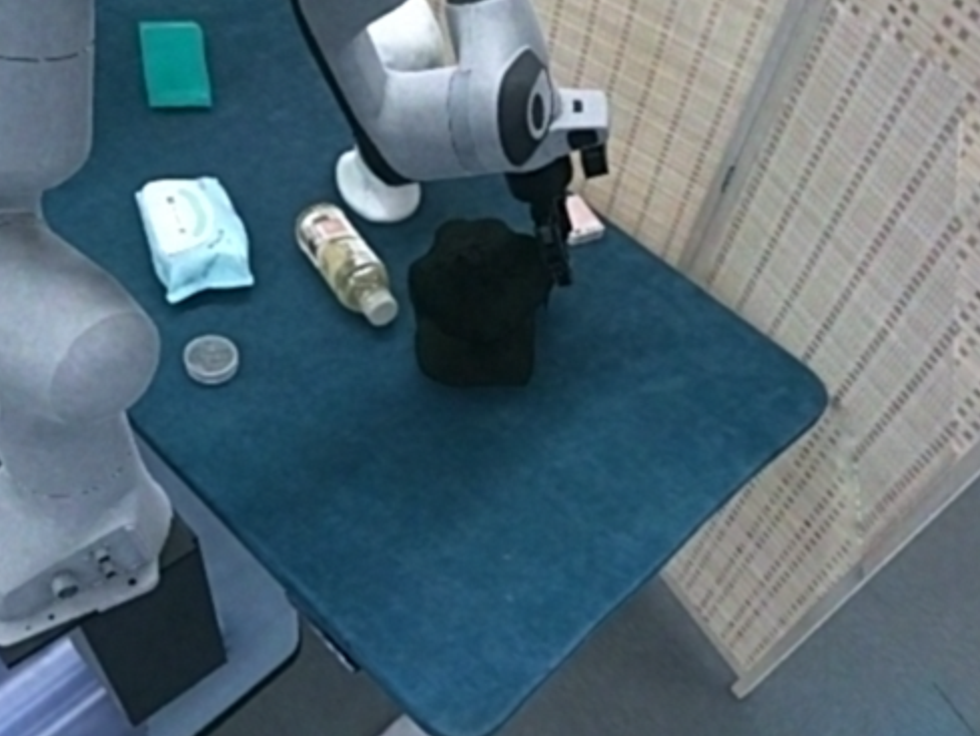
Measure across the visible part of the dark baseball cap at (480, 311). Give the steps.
Actual size: about 21.2 cm
Edges: (480, 218), (480, 386)
Apparent size = 386 - 218 = 168 px
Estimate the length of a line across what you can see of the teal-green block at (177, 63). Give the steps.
Actual size: about 8.5 cm
Edges: (144, 67), (204, 61)
Apparent size = sqrt((204 - 144)^2 + (67 - 61)^2) = 60 px
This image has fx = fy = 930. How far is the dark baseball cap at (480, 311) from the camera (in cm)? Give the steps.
Distance = focal length * actual size / apparent size = 930 * 21.2 / 168 = 117.4 cm
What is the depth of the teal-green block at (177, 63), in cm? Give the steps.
Distance = focal length * actual size / apparent size = 930 * 8.5 / 60 = 131.8 cm
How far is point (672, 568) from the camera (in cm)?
178.9
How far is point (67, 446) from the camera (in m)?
0.753
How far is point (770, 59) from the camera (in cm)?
113.9
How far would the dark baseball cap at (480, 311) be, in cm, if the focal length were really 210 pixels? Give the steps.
Distance = focal length * actual size / apparent size = 210 * 21.2 / 168 = 26.5 cm
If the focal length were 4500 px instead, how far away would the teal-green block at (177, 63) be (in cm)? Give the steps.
Distance = focal length * actual size / apparent size = 4500 * 8.5 / 60 = 637.5 cm
